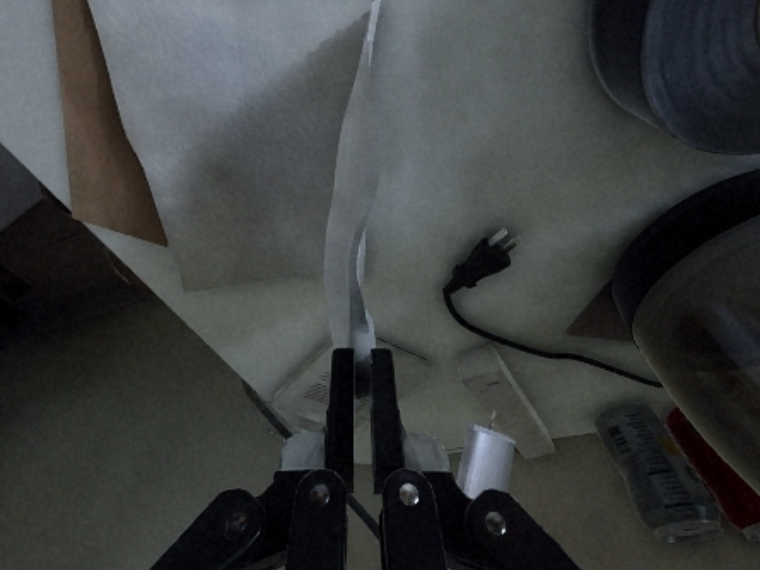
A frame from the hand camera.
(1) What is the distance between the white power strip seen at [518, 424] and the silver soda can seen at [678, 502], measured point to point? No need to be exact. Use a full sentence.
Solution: Taking depth into account, the white power strip seen at [518, 424] and the silver soda can seen at [678, 502] are 0.15 m apart.
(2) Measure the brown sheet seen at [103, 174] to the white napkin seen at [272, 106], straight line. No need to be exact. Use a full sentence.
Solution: The real-world distance between the brown sheet seen at [103, 174] and the white napkin seen at [272, 106] is approximately 0.13 m.
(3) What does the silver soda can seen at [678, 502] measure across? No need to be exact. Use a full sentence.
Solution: For the silver soda can seen at [678, 502], the width is 0.07 m.
